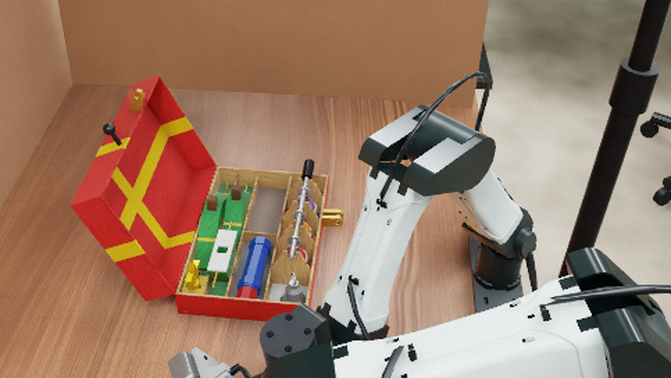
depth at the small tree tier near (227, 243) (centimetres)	123
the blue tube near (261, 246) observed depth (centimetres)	126
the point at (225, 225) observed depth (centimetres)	129
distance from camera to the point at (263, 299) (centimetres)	121
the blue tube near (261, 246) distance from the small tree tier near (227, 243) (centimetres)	6
